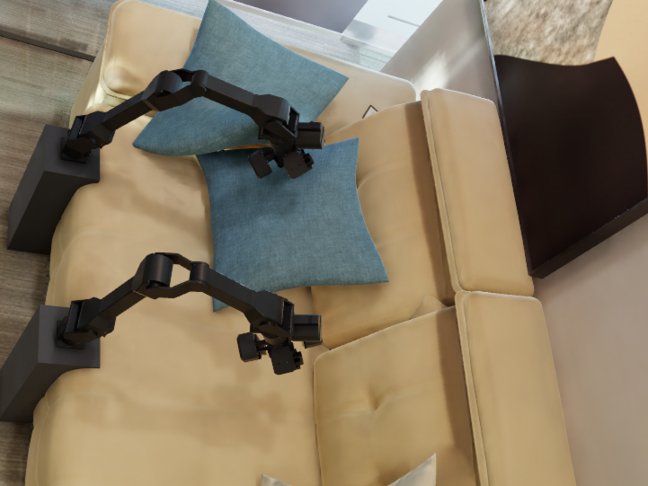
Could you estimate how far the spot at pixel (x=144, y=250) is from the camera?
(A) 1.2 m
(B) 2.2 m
B
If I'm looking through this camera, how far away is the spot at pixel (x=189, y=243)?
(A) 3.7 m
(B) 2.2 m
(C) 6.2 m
B
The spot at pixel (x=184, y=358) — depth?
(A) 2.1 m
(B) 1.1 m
A
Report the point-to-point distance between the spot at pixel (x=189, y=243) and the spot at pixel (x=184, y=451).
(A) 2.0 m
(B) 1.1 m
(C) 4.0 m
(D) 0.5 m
D
